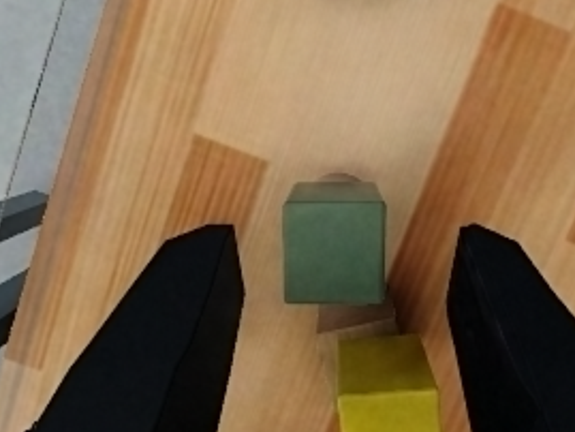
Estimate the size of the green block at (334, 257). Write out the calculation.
Actual size ≈ 3.5 cm
Edge pixels: (334, 181), (334, 303)
Size in pixels = 303 − 181 = 122 px
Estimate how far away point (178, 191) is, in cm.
17.1
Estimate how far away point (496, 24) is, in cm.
16.1
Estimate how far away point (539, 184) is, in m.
0.169
